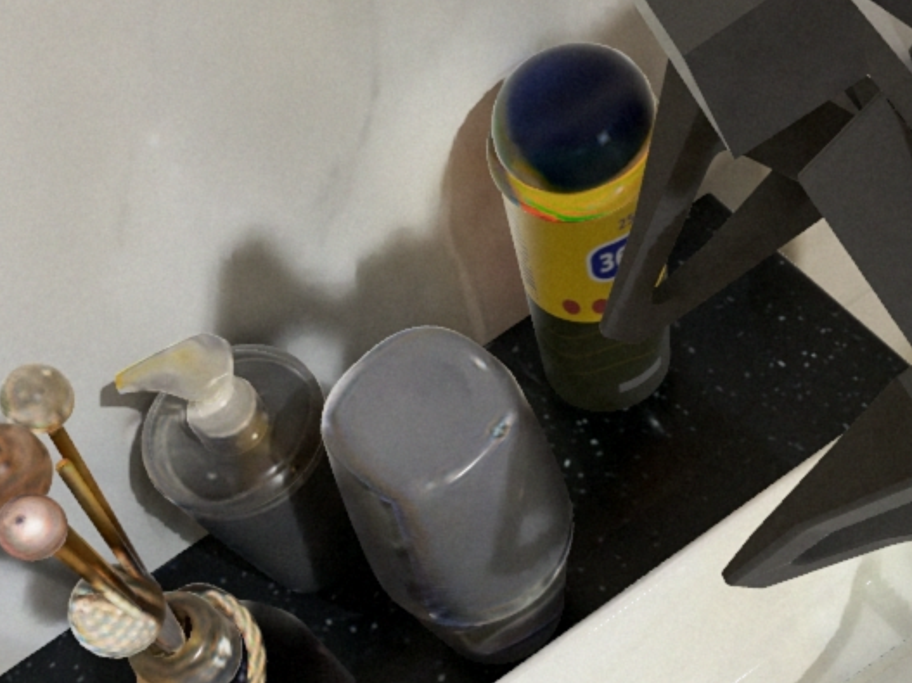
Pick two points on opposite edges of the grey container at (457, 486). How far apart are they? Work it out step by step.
Real span ≈ 7.4 cm
Edge pixels: (353, 524), (541, 430)
Span in the image = sqrt((541 - 353)^2 + (524 - 430)^2) = 210 px
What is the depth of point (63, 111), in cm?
34.6
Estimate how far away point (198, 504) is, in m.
0.433
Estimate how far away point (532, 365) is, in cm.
57.8
